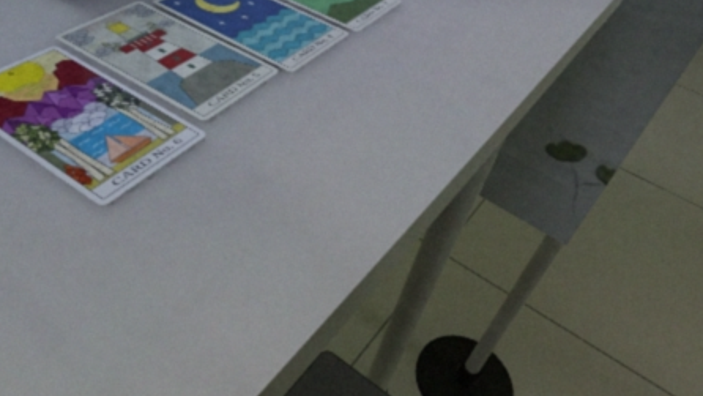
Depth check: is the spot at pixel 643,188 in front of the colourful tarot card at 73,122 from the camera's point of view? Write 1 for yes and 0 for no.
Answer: 0
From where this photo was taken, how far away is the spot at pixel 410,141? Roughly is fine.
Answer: 27 cm
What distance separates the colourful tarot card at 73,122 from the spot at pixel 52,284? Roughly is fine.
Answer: 8 cm
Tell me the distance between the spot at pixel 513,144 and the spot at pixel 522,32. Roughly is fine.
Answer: 29 cm
